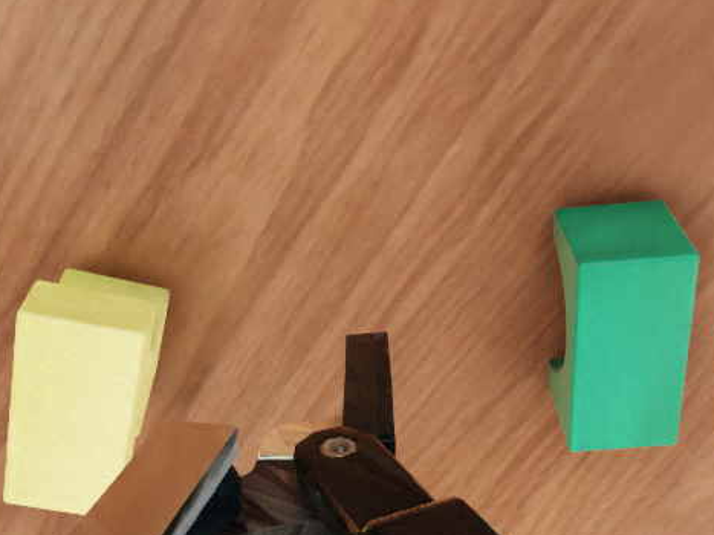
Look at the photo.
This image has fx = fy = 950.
Question: Tell me which of the yellow flat building block seen at column 77, row 335 and the surface at column 493, row 324 sits nearer to the lens. Answer in a sentence.
Answer: Of the yellow flat building block seen at column 77, row 335 and the surface at column 493, row 324, nearest the camera position is the yellow flat building block seen at column 77, row 335.

Question: The green arch block seen at column 627, row 402 to the surface at column 181, row 219, how far? Answer in a sentence.
Answer: Measured in 3D, the distance from the green arch block seen at column 627, row 402 to the surface at column 181, row 219 is 12.6 centimetres.

Question: am i right that the surface at column 90, row 35 is further from camera than the surface at column 702, row 292
Yes or no?
Answer: No

Question: Tell me how far into the scene the green arch block seen at column 627, row 402 sits, measured from the camera. Answer in a sentence.
Answer: The range from the camera to the green arch block seen at column 627, row 402 is 24.9 centimetres.

Question: Distance of the surface at column 615, row 358 from camera < 10 centimetres? Yes or no?
Answer: No

Question: What's the distance from my viewpoint to the surface at column 405, row 40? Answer in a sentence.
Answer: Relative to the camera, the surface at column 405, row 40 sits at a depth of 22.8 centimetres.

Question: Can you tell if the surface at column 181, row 219 is more than 60 centimetres away from the camera? Yes or no?
Answer: No

